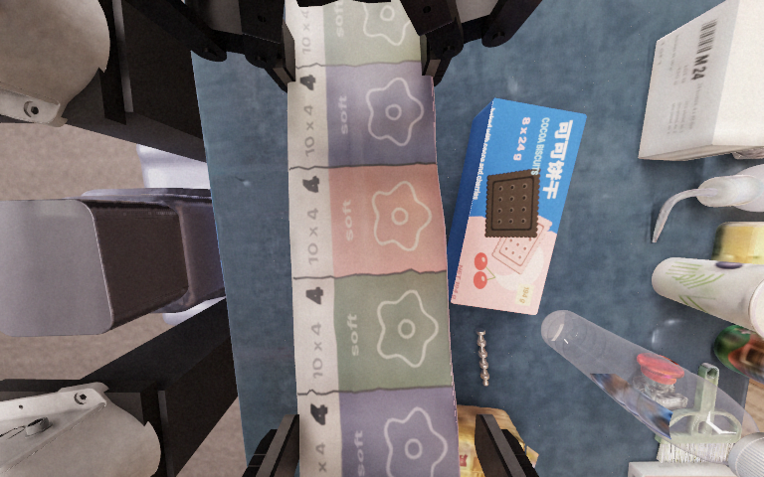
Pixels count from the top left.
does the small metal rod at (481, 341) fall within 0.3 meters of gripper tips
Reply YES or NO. YES
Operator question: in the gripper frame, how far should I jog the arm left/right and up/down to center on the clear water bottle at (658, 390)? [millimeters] To center the clear water bottle at (658, 390) on the tool axis, the gripper moves 206 millimeters right and 29 millimeters down.
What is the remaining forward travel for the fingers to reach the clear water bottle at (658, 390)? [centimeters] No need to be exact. The fingertips would draw even with the clear water bottle at (658, 390) after a forward move of 5 centimeters.
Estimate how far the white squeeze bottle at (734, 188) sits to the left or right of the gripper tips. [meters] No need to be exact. The horizontal offset in the image from the tool tip to the white squeeze bottle at (734, 188) is 0.37 meters right.
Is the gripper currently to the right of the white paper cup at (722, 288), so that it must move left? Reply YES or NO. NO
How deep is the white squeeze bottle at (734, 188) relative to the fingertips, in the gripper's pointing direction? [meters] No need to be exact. The remaining forward travel before the fingers are even with the white squeeze bottle at (734, 188) is 0.14 meters.
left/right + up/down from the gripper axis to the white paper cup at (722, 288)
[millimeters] To line the gripper up with the white paper cup at (722, 288) in its own frame, it should move 339 millimeters right and 27 millimeters up.
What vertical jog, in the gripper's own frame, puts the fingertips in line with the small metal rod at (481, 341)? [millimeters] The TCP, moving up or down in the gripper frame to center on the small metal rod at (481, 341), needs to go 63 millimeters down.
